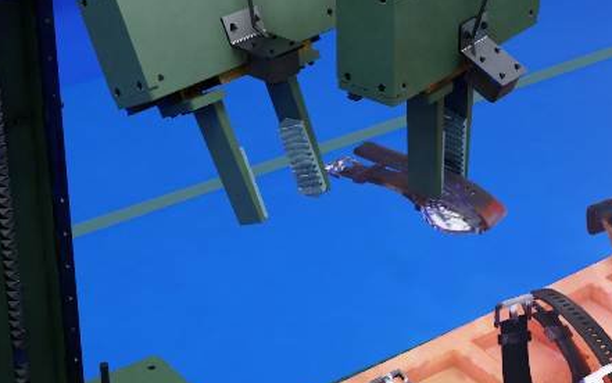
**Question:** What's the camera-distance offset of the surface at x=176, y=351 beyond the surface at x=375, y=6 in centimetres? Format: JSON
**Answer:** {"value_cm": 158}

**Question:** How much extra depth does the surface at x=386, y=349 have over the surface at x=49, y=371 in centimetres? Format: JSON
**Answer:** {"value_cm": 72}

**Question:** Depth to the surface at x=102, y=47, please. Use centimetres. Format: JSON
**Answer:** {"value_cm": 92}

**Question:** I wonder if the surface at x=605, y=335 is further away from the camera than the surface at x=332, y=207. Format: JSON
**Answer:** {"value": false}

**Question:** Give the 3D distance separating the surface at x=375, y=6 and the surface at x=332, y=207. Use centimetres. Format: JSON
**Answer:** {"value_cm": 198}

**Question:** How far off is the surface at x=49, y=371 from the surface at x=176, y=351 in centimetres? Format: JSON
**Answer:** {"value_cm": 72}

**Question:** Between the surface at x=102, y=47 and the surface at x=605, y=335, how far is it in centimetres? Format: JSON
**Answer:** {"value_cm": 39}

